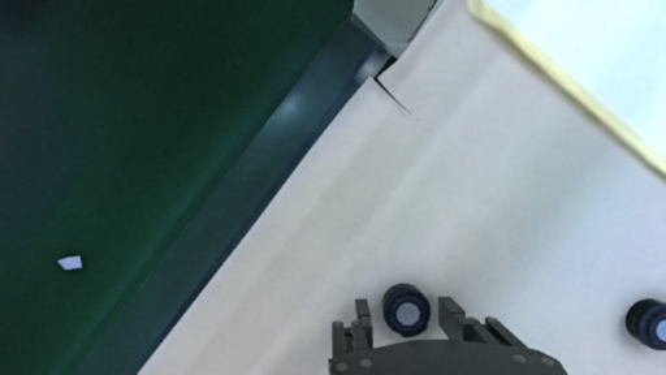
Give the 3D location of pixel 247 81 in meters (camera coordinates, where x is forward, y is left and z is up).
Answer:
(0.197, 0.055, 0.068)

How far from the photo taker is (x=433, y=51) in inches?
6.95

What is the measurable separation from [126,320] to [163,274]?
4.0 centimetres

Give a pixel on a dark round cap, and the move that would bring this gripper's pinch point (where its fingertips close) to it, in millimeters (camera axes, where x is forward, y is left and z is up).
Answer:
[403,307], offset (0, 0, 4)

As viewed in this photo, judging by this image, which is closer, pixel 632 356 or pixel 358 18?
pixel 358 18

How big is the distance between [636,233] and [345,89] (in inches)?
8.11

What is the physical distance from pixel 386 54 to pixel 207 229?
15.7cm

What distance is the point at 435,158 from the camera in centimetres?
19.1

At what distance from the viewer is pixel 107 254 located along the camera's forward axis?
204 mm

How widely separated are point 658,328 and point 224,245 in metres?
0.27

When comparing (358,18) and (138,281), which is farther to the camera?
(138,281)

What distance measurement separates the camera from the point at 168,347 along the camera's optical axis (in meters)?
0.20

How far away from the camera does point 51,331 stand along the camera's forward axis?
20.7cm

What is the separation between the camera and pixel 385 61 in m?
0.19

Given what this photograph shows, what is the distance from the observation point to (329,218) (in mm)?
193

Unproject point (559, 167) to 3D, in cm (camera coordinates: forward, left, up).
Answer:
(19.1, -14.2, 1.3)

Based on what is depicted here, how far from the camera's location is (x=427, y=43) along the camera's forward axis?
171 mm
